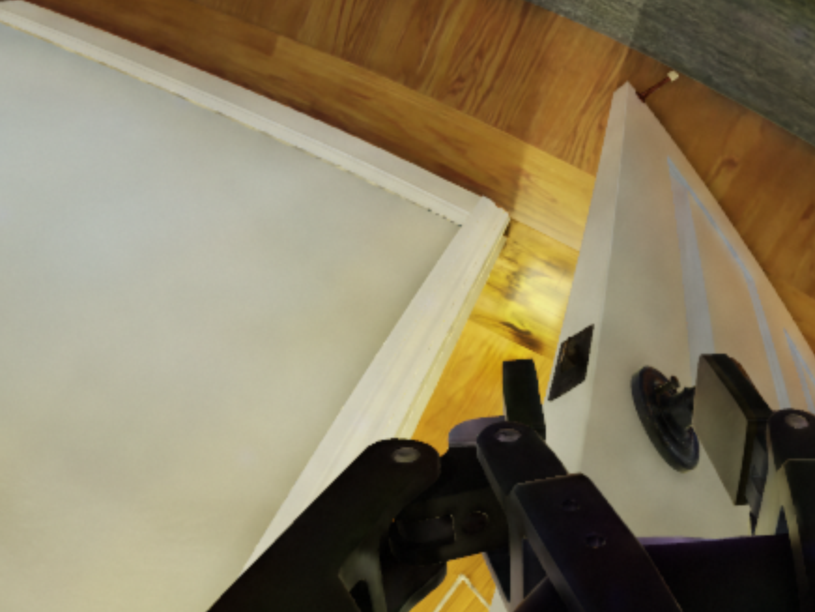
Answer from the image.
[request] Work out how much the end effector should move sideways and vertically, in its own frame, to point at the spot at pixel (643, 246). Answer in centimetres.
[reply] To center the spot at pixel (643, 246) on the tool axis, the gripper moves 9.5 centimetres to the right and 4.6 centimetres down.
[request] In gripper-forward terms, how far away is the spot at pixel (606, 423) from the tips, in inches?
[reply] 4.9 inches or so.
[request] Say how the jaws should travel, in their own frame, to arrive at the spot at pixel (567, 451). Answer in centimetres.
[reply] Move 0.2 centimetres to the right, 7.5 centimetres down and 9.9 centimetres forward.
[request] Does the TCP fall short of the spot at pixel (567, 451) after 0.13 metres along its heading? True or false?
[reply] false
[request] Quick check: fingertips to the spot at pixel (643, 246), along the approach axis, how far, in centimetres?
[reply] 37.8 centimetres in the pointing direction.
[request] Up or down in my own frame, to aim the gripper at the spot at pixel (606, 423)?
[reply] To aim directly at the spot at pixel (606, 423), the end effector must shift, in its own frame, down.
